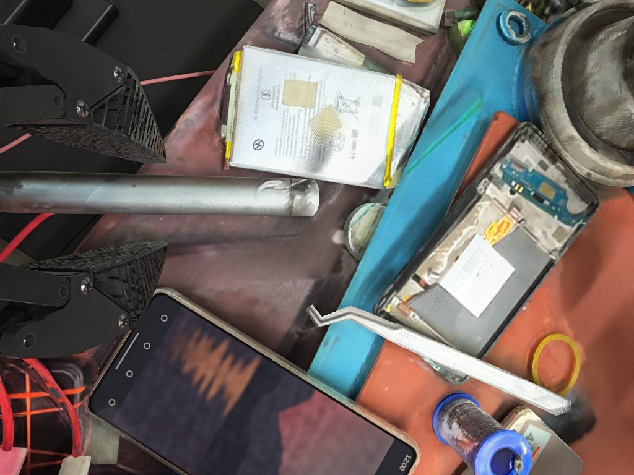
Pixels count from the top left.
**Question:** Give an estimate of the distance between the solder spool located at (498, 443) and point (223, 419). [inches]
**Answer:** 5.4

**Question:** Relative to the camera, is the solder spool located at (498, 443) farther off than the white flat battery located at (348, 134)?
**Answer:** Nope.

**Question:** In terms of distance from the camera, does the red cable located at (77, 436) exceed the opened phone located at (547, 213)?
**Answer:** Nope.

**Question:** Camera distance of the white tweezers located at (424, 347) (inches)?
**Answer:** 8.4

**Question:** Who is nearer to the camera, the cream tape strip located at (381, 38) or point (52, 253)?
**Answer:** cream tape strip located at (381, 38)

